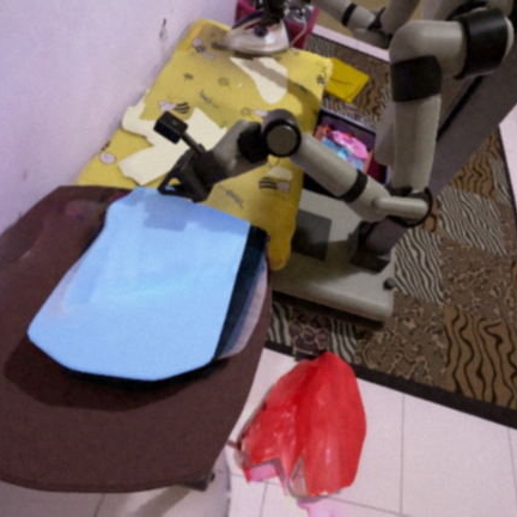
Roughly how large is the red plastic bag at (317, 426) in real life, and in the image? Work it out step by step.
True size ≈ 37.4 cm
Edge pixels: (285, 473), (354, 374)
Apparent size = √((354 - 285)² + (473 - 374)²) = 121 px
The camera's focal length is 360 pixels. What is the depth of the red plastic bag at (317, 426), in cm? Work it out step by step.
Depth = focal length × true size / apparent size = 360 × 37.4 / 121 = 111.3 cm
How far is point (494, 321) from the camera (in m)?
1.593
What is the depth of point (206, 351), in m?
0.578
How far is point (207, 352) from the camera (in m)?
0.578
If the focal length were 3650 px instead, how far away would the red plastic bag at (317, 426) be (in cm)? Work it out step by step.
Depth = focal length × true size / apparent size = 3650 × 37.4 / 121 = 1128.2 cm
